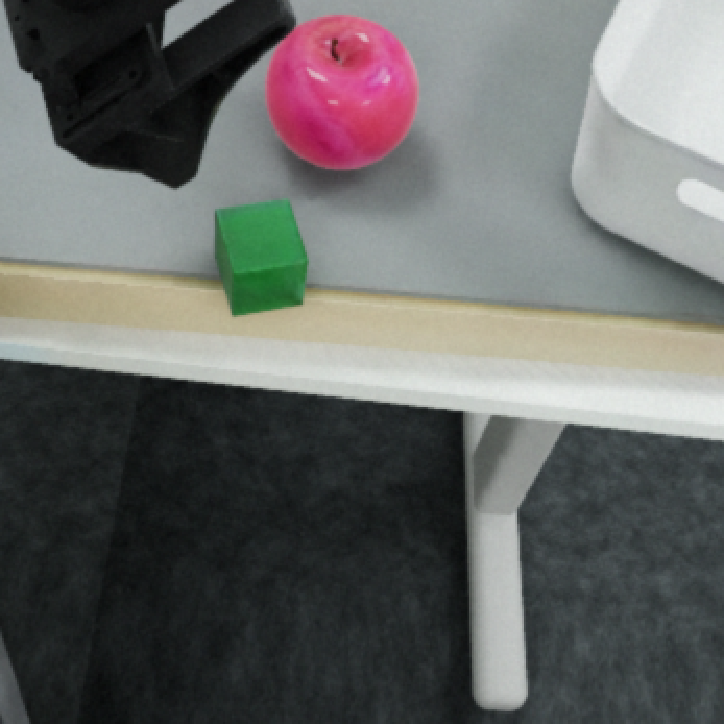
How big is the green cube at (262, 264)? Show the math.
True span ≈ 5.5 cm
Edge pixels: (252, 203), (270, 310)
Span in the image = √((270 - 252)² + (310 - 203)²) = 109 px
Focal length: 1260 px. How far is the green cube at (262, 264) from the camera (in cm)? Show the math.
Distance from the camera = focal length · true span / span in the image = 1260 · 5.5 / 109 = 63.6 cm
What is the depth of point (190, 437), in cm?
146.6
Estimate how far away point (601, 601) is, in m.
1.418
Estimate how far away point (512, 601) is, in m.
1.352
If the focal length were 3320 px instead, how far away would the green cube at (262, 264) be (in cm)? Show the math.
Distance from the camera = focal length · true span / span in the image = 3320 · 5.5 / 109 = 167.5 cm
